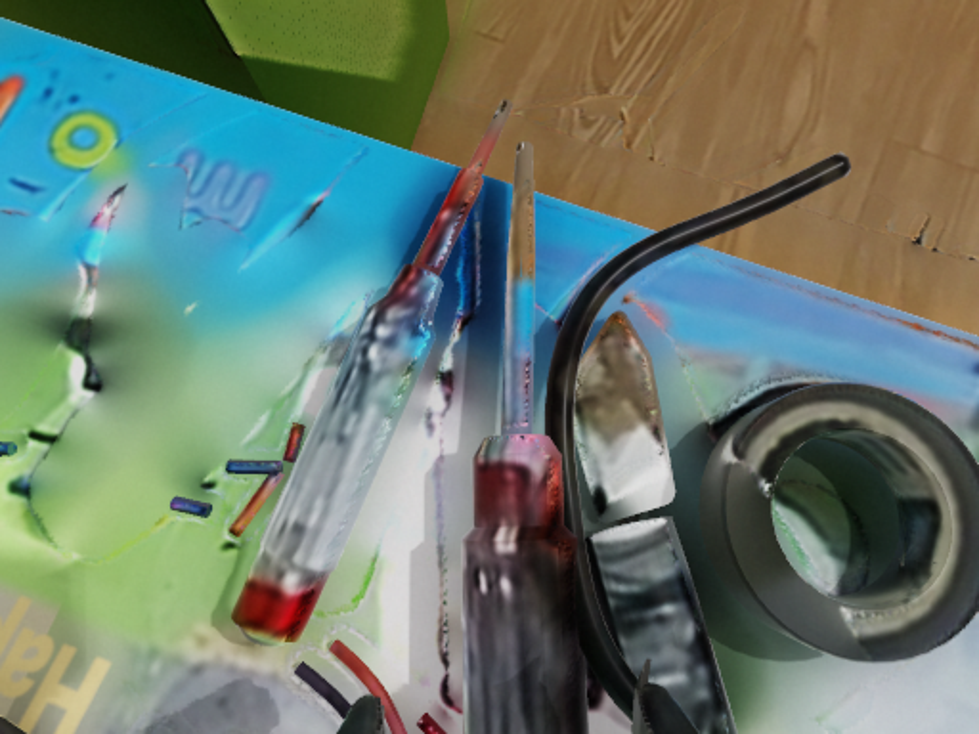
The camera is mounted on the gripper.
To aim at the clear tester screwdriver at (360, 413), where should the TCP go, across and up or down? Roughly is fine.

Adjust 3 centimeters to the left and 2 centimeters up.

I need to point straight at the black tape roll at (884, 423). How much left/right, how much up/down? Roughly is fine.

The offset is 8 centimeters to the right and 2 centimeters up.

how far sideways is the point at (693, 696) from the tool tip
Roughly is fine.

3 centimeters to the right, roughly.

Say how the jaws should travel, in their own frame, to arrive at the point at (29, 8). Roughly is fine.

The fingertips will meet the point at (29, 8) after a gripper-frame move of 20 centimeters to the left, 11 centimeters up and 25 centimeters forward.

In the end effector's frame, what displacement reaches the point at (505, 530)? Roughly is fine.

0 centimeters to the left, 1 centimeter up and 3 centimeters forward, gripper frame.

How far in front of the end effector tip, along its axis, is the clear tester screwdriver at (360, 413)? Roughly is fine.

5 centimeters in the pointing direction.

